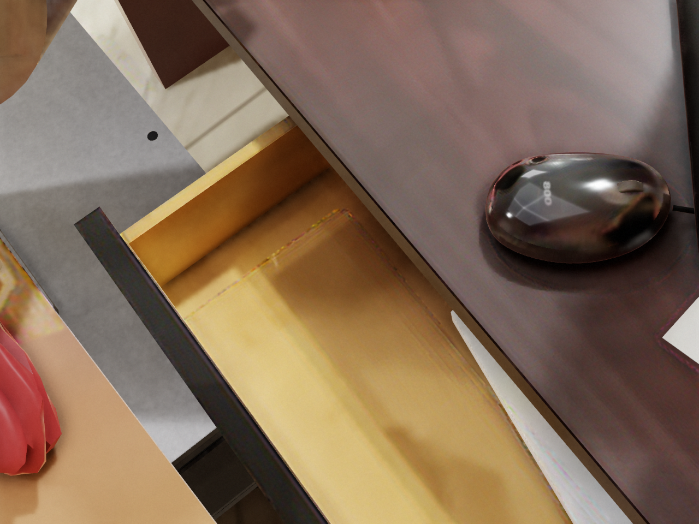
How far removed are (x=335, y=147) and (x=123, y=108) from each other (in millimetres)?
481

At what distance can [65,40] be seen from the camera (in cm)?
116.7

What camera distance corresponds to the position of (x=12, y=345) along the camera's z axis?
29.7cm

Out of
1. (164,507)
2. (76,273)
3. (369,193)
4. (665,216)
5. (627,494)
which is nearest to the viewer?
(164,507)

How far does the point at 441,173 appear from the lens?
677 mm

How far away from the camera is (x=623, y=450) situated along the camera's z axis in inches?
23.67

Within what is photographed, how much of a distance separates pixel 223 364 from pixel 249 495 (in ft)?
2.163

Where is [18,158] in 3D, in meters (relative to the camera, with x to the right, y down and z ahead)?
(-0.295, -0.092, 1.122)

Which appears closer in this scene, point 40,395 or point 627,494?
point 40,395

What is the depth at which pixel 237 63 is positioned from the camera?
162.7 centimetres

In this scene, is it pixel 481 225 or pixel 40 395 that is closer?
pixel 40 395

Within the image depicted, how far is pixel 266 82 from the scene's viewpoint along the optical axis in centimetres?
73.5

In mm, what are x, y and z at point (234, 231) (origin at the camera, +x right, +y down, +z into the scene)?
(-72, -19, 793)

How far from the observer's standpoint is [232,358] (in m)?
0.761

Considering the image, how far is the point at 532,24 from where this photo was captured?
0.706 metres

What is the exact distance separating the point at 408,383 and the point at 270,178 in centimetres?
15.2

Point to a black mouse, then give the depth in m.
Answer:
(563, 219), 0.626 m

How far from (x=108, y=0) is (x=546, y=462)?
1.190 metres
